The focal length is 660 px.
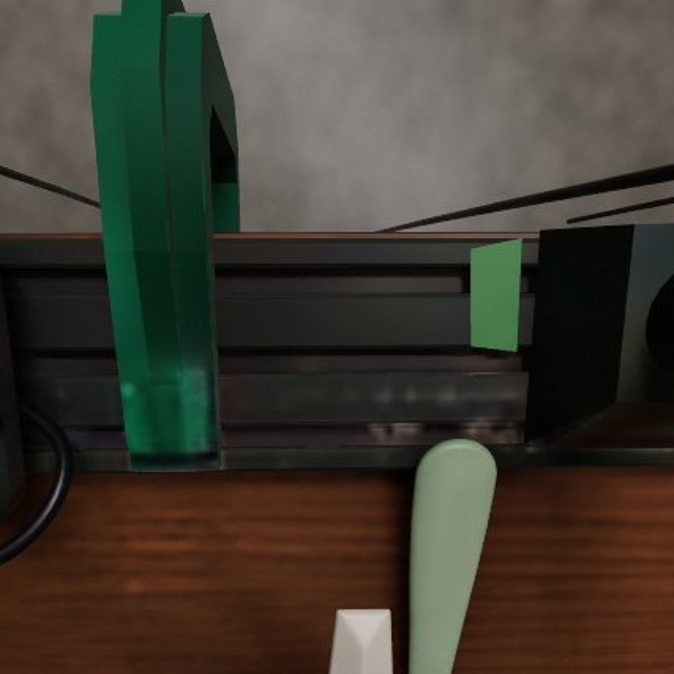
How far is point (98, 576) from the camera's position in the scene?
195 mm

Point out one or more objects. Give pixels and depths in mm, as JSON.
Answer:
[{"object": "light green fork", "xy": [463, 509], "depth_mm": 175}]

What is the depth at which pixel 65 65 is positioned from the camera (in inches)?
34.98

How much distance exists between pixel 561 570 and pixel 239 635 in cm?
10.9

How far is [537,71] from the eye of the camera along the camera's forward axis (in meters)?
0.936

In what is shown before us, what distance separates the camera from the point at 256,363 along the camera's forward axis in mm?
181

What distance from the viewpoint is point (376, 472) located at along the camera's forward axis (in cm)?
19.9

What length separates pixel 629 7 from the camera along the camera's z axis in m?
0.939

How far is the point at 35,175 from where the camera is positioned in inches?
35.18

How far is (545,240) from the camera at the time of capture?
175 millimetres

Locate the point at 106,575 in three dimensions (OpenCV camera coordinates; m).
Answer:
(-0.074, 0.077, 0.195)

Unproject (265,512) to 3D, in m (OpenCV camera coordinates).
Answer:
(-0.023, 0.057, 0.198)
